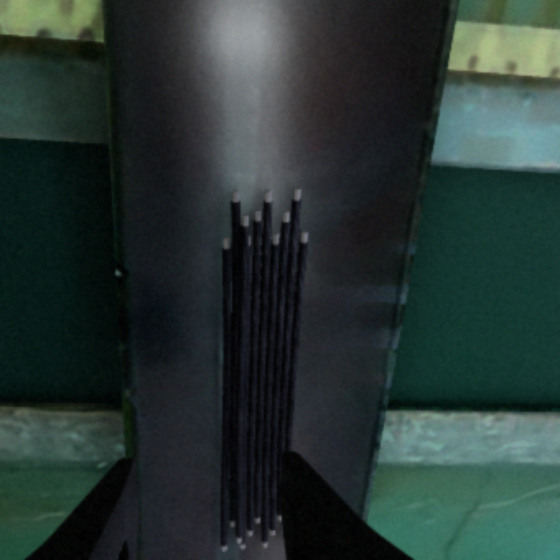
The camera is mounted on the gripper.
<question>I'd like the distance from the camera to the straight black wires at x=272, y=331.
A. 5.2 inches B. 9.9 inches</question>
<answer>A</answer>
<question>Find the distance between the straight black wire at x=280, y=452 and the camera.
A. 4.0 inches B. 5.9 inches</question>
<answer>B</answer>
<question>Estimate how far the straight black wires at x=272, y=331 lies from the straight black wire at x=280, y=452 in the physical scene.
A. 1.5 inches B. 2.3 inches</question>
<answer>A</answer>
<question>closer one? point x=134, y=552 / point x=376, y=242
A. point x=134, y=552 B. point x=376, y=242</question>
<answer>A</answer>
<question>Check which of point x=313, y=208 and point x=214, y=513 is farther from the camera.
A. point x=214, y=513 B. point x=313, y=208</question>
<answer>A</answer>
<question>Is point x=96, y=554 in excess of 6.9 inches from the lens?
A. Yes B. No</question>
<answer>B</answer>
